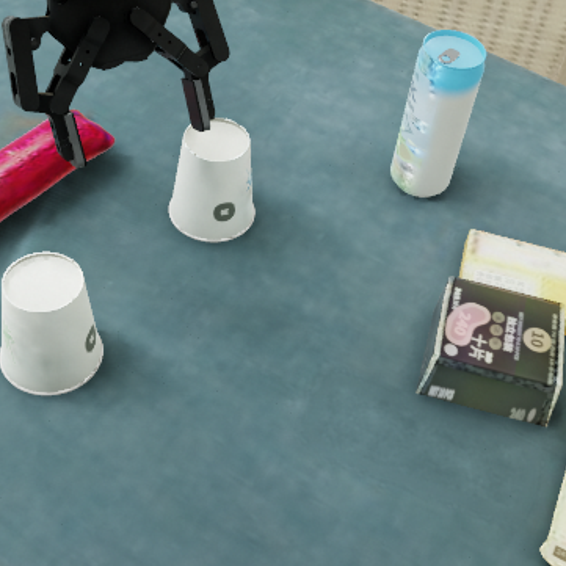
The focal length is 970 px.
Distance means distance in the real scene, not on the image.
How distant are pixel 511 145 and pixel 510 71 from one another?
0.120m

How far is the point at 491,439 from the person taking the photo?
69.6cm

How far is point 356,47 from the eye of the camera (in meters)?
0.991

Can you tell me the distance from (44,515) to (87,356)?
0.111 metres

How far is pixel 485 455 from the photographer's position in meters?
0.687

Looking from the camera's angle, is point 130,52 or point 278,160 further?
point 278,160

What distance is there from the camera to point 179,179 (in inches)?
30.41

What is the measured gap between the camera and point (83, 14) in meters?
0.621

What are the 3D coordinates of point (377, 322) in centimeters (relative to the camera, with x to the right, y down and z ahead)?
(7.4, 3.0, 75.6)

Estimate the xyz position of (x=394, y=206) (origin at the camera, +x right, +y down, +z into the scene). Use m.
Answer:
(0.098, -0.068, 0.843)

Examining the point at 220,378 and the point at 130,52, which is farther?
the point at 220,378

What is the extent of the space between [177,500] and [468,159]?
1.423 ft

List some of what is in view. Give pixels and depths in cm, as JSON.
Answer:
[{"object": "white paper cup", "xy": [46, 286], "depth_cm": 64.9}, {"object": "black snack box", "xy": [474, 337], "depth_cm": 69.6}]

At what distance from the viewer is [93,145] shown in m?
0.807

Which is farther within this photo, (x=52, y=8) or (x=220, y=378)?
(x=220, y=378)

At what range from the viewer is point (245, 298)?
0.759 metres

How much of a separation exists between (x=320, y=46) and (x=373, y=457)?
0.479m

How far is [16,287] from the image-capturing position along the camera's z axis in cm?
64.6
